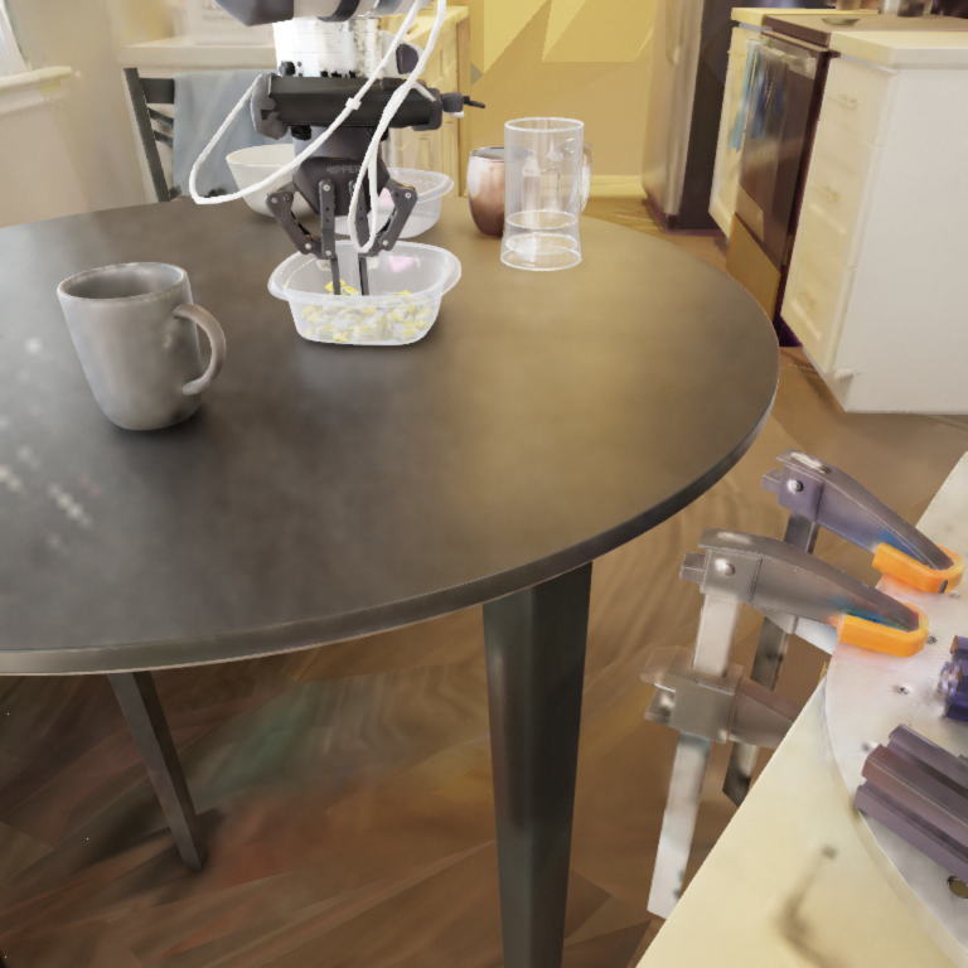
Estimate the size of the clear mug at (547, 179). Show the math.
Physical size ≈ 17.8 cm
Opposite edges: (545, 270), (549, 117)
Size in pixels = sqrt((549 - 545)^2 + (270 - 117)^2) = 153 px
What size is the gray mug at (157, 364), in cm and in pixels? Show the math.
Physical size ≈ 13.0 cm
Opposite edges: (122, 264), (178, 422)
Size in pixels = sqrt((178 - 122)^2 + (422 - 264)^2) = 168 px
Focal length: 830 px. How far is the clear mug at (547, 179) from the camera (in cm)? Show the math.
Distance = focal length * physical size / size in pixels = 830 * 17.8 / 153 = 96.6 cm
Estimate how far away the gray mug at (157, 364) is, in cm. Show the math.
Distance = focal length * physical size / size in pixels = 830 * 13.0 / 168 = 64.2 cm
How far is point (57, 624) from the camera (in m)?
0.45
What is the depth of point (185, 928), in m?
1.06
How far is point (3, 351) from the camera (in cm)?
77.6
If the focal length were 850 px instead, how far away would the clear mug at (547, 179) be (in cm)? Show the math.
Distance = focal length * physical size / size in pixels = 850 * 17.8 / 153 = 98.9 cm
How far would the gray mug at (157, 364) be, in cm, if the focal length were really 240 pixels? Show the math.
Distance = focal length * physical size / size in pixels = 240 * 13.0 / 168 = 18.6 cm
